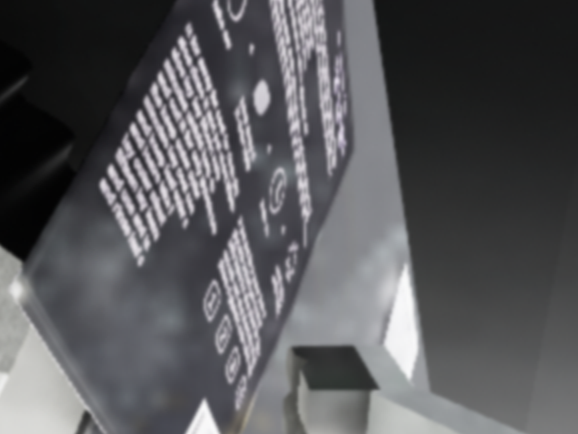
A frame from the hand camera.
the depth at the packet at column 123, row 307?
Answer: ~160mm
Estimate the distance from the camera to the spot at pixel column 37, row 415.
Answer: ~165mm
Find the distance between the spot at pixel column 279, row 55 and the camera.
Answer: ~221mm
